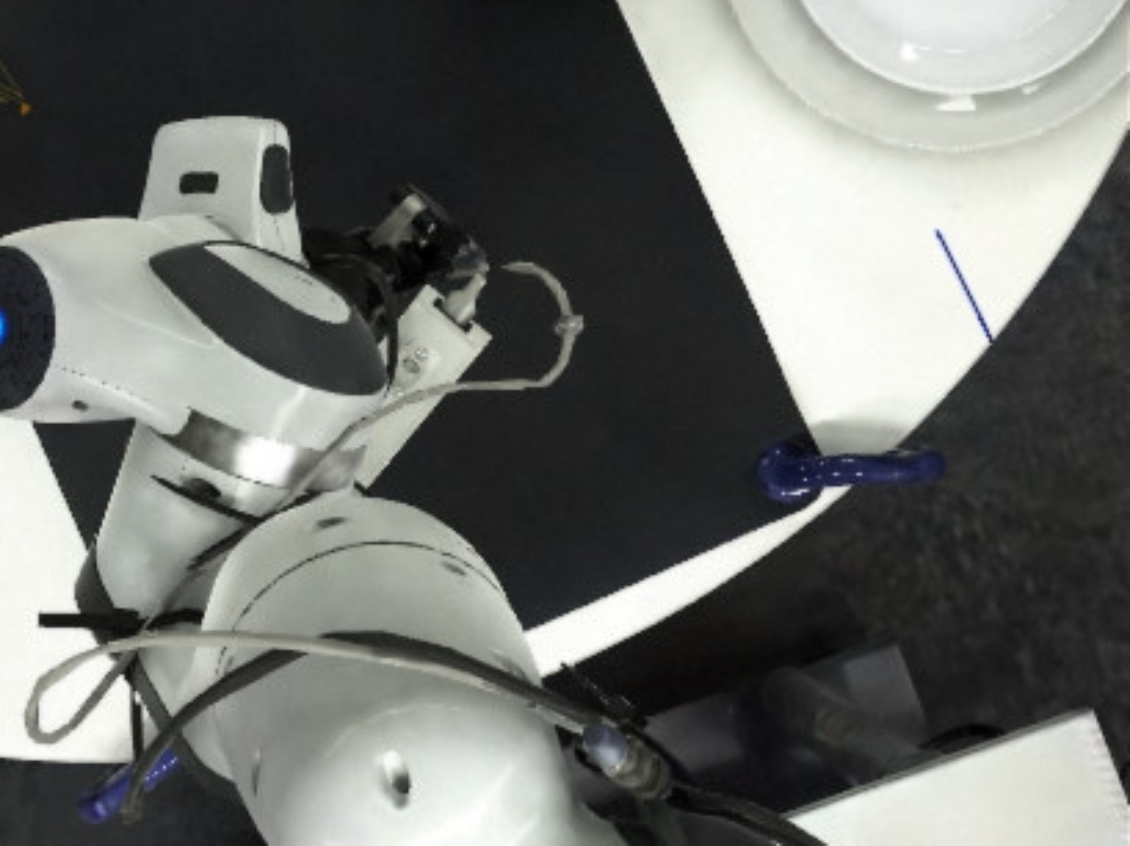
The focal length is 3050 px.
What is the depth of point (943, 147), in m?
1.565
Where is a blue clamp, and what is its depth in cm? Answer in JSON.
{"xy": [780, 482], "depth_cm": 156.8}
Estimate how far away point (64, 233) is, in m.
1.282
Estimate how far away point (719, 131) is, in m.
1.597
